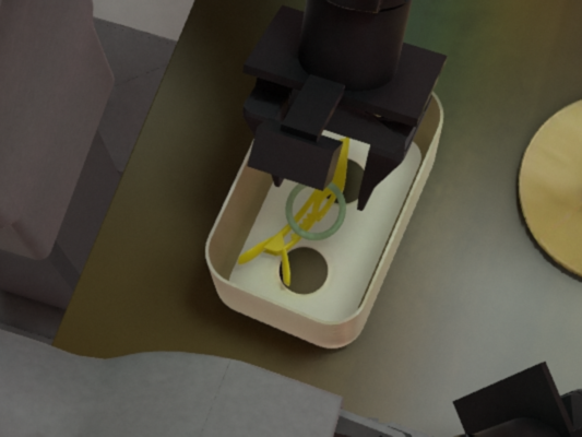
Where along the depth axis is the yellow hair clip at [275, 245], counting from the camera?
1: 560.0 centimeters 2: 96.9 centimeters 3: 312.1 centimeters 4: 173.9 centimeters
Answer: 2
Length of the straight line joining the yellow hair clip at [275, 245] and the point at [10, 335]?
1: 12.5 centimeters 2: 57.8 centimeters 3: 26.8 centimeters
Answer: 3
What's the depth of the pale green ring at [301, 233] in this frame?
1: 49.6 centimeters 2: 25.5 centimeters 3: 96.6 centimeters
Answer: 3
